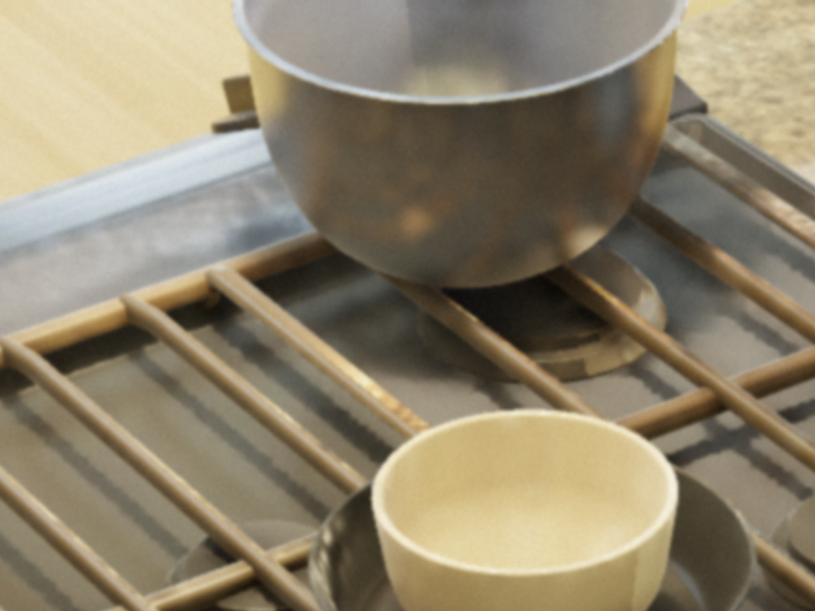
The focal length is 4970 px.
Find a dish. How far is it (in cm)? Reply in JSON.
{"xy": [490, 563], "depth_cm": 195.4}
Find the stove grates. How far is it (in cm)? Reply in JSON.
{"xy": [24, 357], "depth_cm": 214.1}
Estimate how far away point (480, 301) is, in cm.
218.9
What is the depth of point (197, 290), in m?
2.201
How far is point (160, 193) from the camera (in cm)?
228.7
